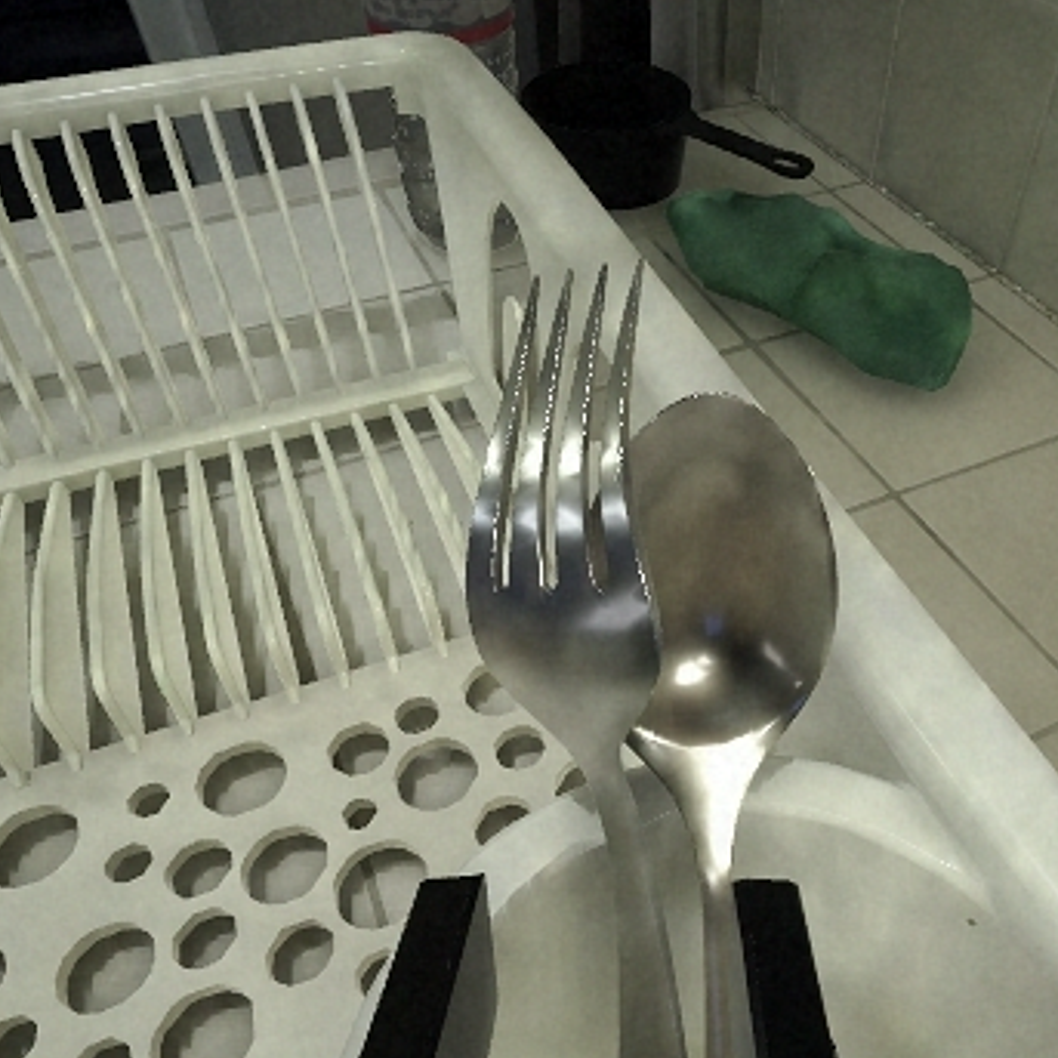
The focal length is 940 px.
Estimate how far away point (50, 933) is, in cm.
23.4
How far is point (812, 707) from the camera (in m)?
0.18
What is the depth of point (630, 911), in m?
0.15
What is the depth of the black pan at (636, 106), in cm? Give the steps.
Actual span ~ 7.0 cm
Edge pixels: (655, 65), (677, 187)
Span in the image = sqrt((677 - 655)**2 + (187 - 65)**2) = 124 px
Depth = focal length * actual span / span in the image = 940 * 7.0 / 124 = 53.1 cm
